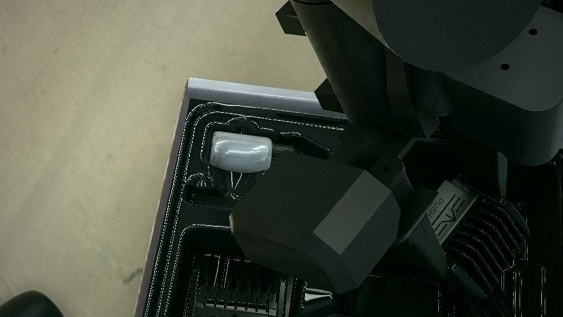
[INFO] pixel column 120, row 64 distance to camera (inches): 22.6
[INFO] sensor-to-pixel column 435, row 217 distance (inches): 17.5
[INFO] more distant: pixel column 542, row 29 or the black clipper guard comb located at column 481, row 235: black clipper guard comb located at column 481, row 235
